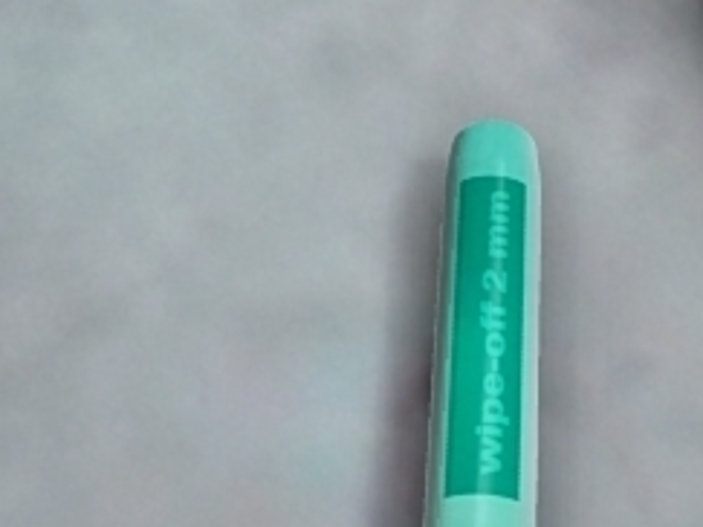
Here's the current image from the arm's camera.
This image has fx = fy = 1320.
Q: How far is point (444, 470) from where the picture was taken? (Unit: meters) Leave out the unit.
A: 0.19
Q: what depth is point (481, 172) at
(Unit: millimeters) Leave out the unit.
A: 214
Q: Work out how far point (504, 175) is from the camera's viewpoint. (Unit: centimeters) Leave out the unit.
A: 21
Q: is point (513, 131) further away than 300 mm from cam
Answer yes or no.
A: no
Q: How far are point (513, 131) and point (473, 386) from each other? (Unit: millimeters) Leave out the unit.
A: 49
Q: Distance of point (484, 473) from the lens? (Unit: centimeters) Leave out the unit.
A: 18
